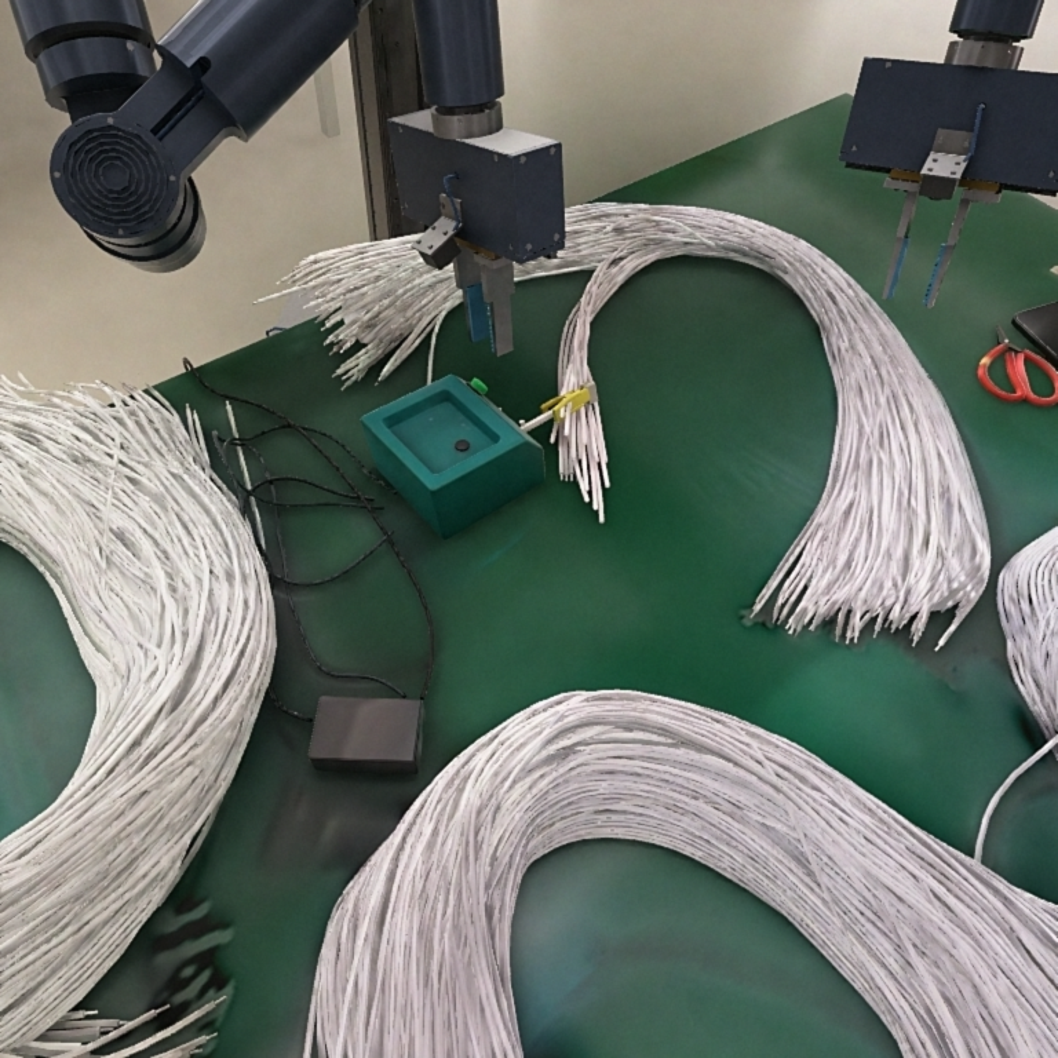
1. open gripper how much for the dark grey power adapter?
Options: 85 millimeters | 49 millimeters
49 millimeters
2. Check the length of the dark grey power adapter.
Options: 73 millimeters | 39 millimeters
73 millimeters
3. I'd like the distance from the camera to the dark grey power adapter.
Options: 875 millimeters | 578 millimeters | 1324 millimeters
578 millimeters
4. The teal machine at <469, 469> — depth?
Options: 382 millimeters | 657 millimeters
657 millimeters
